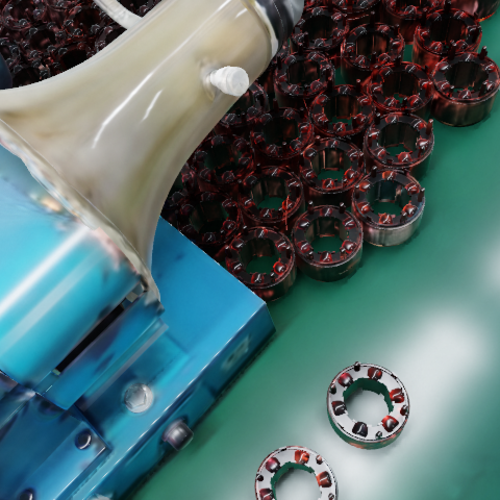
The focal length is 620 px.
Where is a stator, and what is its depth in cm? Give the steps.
Pixel: (378, 434)
Opposite edges: (351, 445), (382, 366)
Size in the image = sqrt((382 - 351)^2 + (445 - 366)^2) = 85 px
Real size ≈ 5.3 cm
Distance = focal length * real size / size in the image = 620 * 5.3 / 85 = 38.7 cm
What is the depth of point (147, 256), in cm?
34.0
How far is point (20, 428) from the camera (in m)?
0.33
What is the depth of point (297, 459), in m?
0.38
